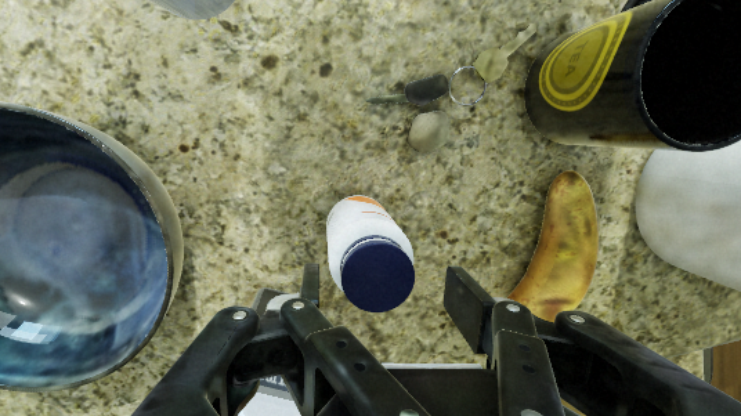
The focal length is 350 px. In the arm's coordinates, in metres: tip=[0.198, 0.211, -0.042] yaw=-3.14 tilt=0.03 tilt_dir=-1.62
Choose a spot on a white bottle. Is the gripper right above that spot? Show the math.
White bottle: at (361, 224)
Going straight down, the gripper lands at: (377, 271)
Gap right in the image ≈ -0.006 m
Gap up in the image ≈ 0.018 m
Image right, in the arm's axes = (cos(yaw), sin(yaw)) = (cos(-3.14), sin(-3.14)) = (-1.000, -0.002)
Image up, in the arm's axes = (-sin(yaw), cos(yaw)) = (0.002, -1.000)
Move = gap right * image right + gap up * image up = -0.006 * (-1.000, -0.002) + 0.018 * (0.002, -1.000) = (0.006, -0.018) m
Target = tip + move = (0.198, 0.211) + (0.006, -0.018) = (0.204, 0.193) m
Length of the move = sqrt(0.006^2 + (-0.018)^2) = 0.019 m
Lined up (within 0.02 m)? 0.019 < 0.02, so yes
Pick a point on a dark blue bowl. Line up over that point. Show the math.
Dark blue bowl: at (33, 209)
Going straight down, the gripper lands at: (377, 271)
Gap right in the image ≈ -0.245 m
Gap up in the image ≈ 0.002 m
Image right, in the arm's axes = (cos(yaw), sin(yaw)) = (cos(-3.14), sin(-3.14)) = (-1.000, -0.002)
Image up, in the arm's axes = (-sin(yaw), cos(yaw)) = (0.002, -1.000)
Move = gap right * image right + gap up * image up = -0.245 * (-1.000, -0.002) + 0.002 * (0.002, -1.000) = (0.245, -0.002) m
Target = tip + move = (0.198, 0.211) + (0.245, -0.002) = (0.443, 0.209) m
Length of the move = sqrt(0.245^2 + (-0.002)^2) = 0.245 m
Lined up before moving (within 0.02 m)? 0.245 >= 0.02, so no
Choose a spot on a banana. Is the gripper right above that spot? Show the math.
Banana: at (571, 248)
Going straight down, the gripper lands at: (377, 271)
Gap right in the image ≈ 0.159 m
Gap up in the image ≈ -0.009 m (measured in the arm's xy plane; from this camera angle, the point appears above the landing spot)
Image right, in the arm's axes = (cos(yaw), sin(yaw)) = (cos(-3.14), sin(-3.14)) = (-1.000, -0.002)
Image up, in the arm's axes = (-sin(yaw), cos(yaw)) = (0.002, -1.000)
Move = gap right * image right + gap up * image up = 0.159 * (-1.000, -0.002) + (-0.009) * (0.002, -1.000) = (-0.159, 0.009) m
Target = tip + move = (0.198, 0.211) + (-0.159, 0.009) = (0.039, 0.220) m
Length of the move = sqrt((-0.159)^2 + 0.009^2) = 0.159 m
Lined up (within 0.02 m)? 0.159 >= 0.02, so no
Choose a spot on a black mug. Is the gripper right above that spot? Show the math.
Black mug: at (718, 76)
Going straight down, the gripper lands at: (377, 271)
Gap right in the image ≈ 0.202 m
Gap up in the image ≈ 0.110 m
Image right, in the arm's axes = (cos(yaw), sin(yaw)) = (cos(-3.14), sin(-3.14)) = (-1.000, -0.002)
Image up, in the arm's axes = (-sin(yaw), cos(yaw)) = (0.002, -1.000)
Move = gap right * image right + gap up * image up = 0.202 * (-1.000, -0.002) + 0.110 * (0.002, -1.000) = (-0.202, -0.110) m
Target = tip + move = (0.198, 0.211) + (-0.202, -0.110) = (-0.004, 0.101) m
Length of the move = sqrt((-0.202)^2 + (-0.110)^2) = 0.230 m
Lined up (within 0.02 m)? 0.230 >= 0.02, so no
